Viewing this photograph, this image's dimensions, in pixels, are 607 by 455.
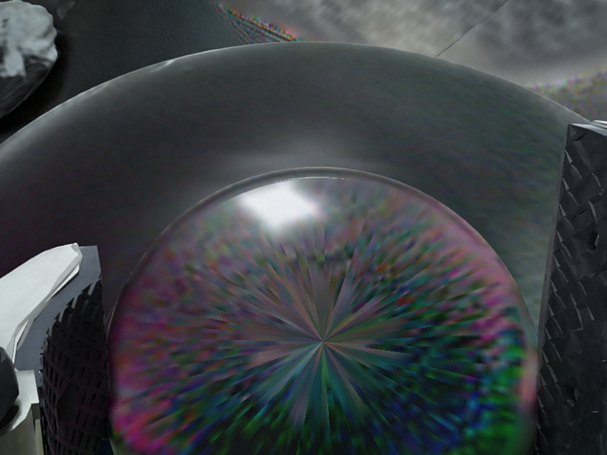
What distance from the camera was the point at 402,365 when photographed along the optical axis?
99mm

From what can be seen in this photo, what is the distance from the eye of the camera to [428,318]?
102 millimetres

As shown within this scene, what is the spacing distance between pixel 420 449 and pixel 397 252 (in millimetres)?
26

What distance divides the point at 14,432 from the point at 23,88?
1.261 feet

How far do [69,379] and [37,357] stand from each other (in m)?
0.01

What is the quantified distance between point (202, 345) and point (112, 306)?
0.03 metres

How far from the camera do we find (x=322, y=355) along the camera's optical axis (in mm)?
99

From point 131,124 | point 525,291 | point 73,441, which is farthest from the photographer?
point 131,124

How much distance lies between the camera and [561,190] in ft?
0.29

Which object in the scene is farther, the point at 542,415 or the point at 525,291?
the point at 525,291

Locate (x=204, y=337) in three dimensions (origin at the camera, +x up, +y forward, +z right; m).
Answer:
(-0.014, 0.101, -0.012)

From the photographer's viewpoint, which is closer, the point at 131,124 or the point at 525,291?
the point at 525,291

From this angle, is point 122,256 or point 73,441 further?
point 122,256

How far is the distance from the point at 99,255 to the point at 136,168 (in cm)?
1.8

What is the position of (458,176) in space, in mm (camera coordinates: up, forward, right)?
(9, 141, 27)

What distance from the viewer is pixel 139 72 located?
17.1 centimetres

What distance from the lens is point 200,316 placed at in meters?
0.10

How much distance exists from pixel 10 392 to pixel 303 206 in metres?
0.06

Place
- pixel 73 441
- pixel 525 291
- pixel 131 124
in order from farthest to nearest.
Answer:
1. pixel 131 124
2. pixel 525 291
3. pixel 73 441

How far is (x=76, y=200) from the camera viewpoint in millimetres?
140

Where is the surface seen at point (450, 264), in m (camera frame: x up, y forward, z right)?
(-0.005, 0.106, 0.019)

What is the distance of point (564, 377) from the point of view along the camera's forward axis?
0.303 ft

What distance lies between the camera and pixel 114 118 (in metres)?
0.15
